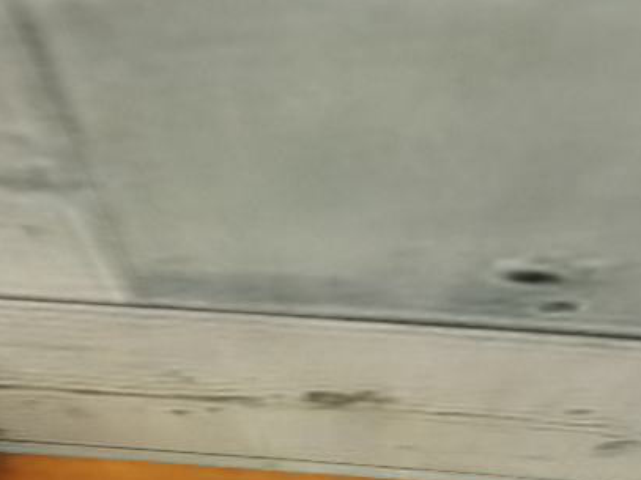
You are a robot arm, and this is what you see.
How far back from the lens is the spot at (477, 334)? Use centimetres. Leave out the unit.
14.4
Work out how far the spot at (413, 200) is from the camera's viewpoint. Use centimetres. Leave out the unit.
10.7
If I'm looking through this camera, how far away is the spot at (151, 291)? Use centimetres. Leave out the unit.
13.9
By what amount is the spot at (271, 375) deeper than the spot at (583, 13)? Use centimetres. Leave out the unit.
9.4
